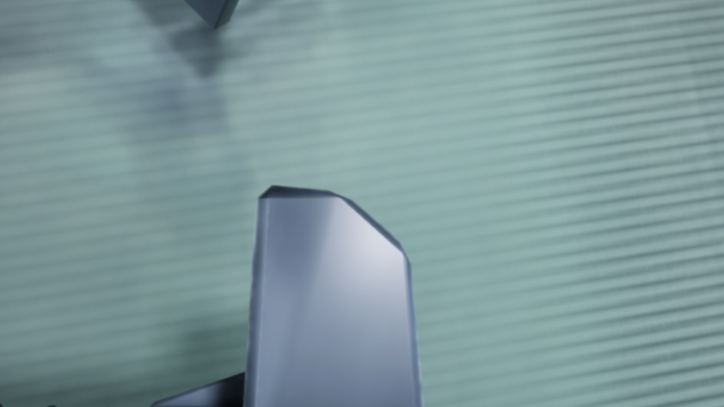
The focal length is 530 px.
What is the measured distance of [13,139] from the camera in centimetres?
21.9

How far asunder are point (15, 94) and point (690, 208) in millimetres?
307

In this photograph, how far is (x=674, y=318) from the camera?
24.2cm

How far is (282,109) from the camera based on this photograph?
234 millimetres

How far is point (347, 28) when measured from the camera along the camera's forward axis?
242 millimetres

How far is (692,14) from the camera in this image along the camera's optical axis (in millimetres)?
263

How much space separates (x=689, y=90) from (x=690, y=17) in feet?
0.12

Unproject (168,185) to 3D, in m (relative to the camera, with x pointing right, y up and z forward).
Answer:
(-0.084, 0.008, 0.224)

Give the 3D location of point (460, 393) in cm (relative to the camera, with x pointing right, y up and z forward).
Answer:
(4.2, -8.2, 22.7)

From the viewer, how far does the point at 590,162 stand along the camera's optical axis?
0.25 meters

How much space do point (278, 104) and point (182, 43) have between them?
0.05 metres

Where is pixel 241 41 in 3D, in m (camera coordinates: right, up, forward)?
(-0.055, 0.073, 0.236)

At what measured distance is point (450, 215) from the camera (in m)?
0.24

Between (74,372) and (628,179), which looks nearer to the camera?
(74,372)

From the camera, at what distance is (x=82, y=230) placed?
0.22 m

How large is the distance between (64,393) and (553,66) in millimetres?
258

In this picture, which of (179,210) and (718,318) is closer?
(179,210)

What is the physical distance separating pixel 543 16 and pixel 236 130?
15.5cm

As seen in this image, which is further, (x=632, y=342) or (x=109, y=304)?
(x=632, y=342)

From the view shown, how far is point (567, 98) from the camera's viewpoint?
25.0 centimetres

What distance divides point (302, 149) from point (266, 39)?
0.174ft
